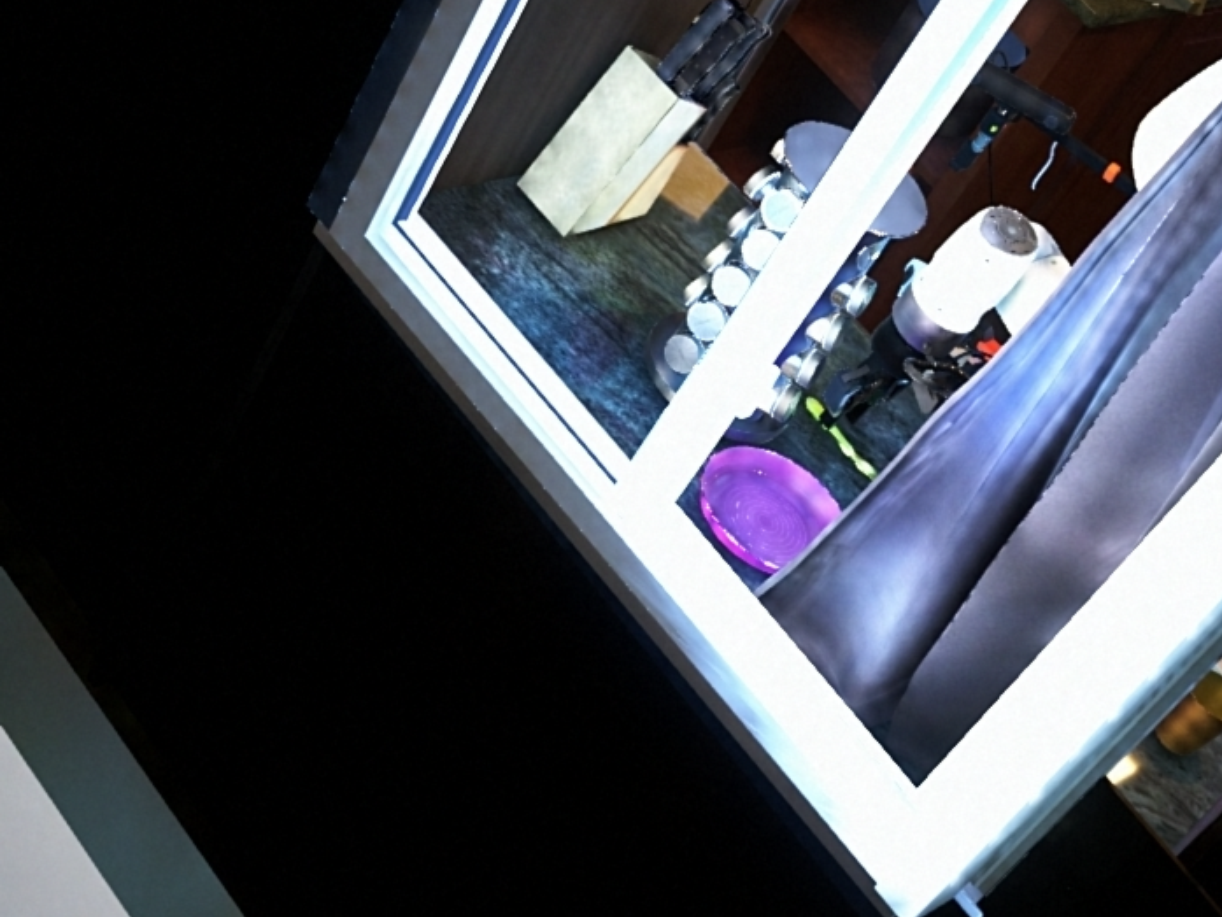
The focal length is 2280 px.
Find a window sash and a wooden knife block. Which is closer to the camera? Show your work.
Window sash: at (951, 765), depth: about 212.1 cm
Wooden knife block: at (686, 95), depth: about 271.2 cm
Comparison: 212.1 < 271.2
Closer: window sash
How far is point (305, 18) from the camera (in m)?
2.616
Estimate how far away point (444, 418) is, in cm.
257.1
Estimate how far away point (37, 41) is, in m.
2.974
